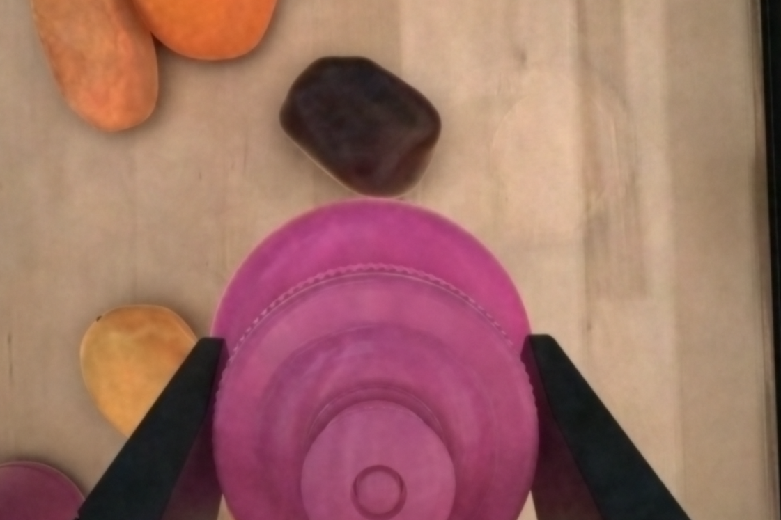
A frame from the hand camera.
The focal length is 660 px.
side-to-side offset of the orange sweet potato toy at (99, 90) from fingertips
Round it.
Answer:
left 12 cm
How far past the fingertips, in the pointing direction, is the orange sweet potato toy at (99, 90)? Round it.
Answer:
~20 cm
